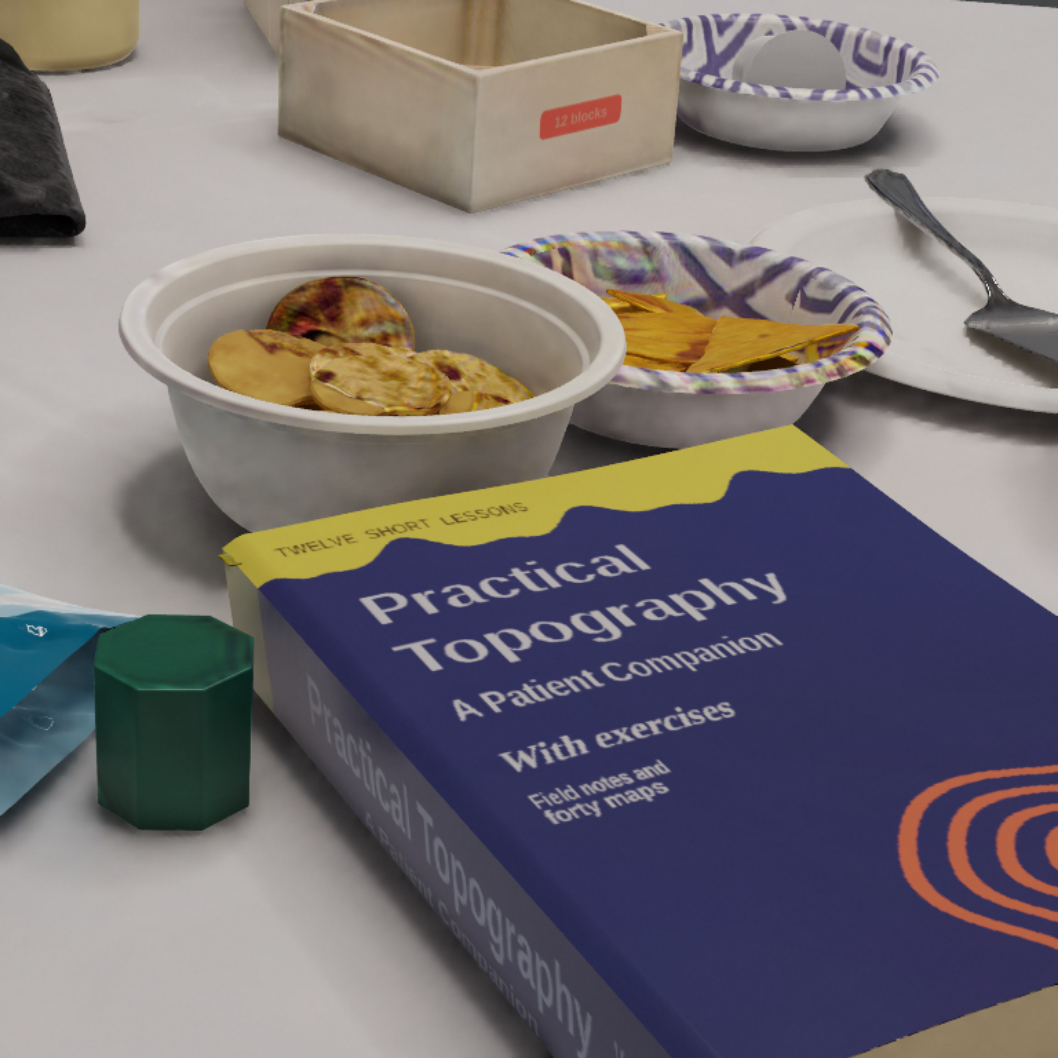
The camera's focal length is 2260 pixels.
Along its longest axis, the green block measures 54mm.
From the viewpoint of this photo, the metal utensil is 978mm away.
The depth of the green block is 538mm.
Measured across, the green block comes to 38mm.
